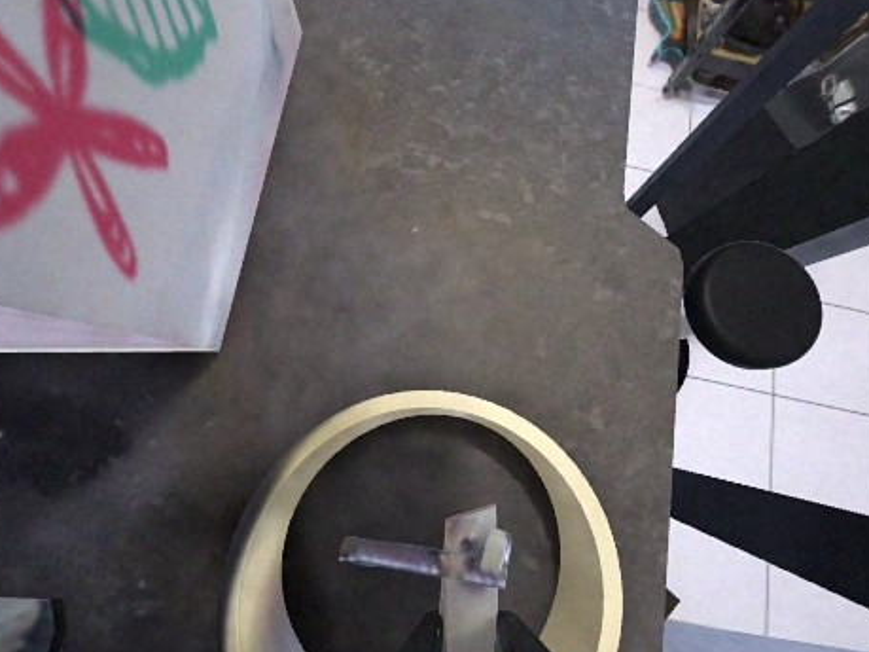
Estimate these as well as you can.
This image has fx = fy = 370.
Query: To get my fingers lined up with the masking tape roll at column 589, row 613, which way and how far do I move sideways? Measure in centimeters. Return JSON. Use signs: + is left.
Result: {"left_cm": -3.2}
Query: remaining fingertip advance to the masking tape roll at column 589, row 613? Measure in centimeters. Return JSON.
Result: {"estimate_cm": 2.0}
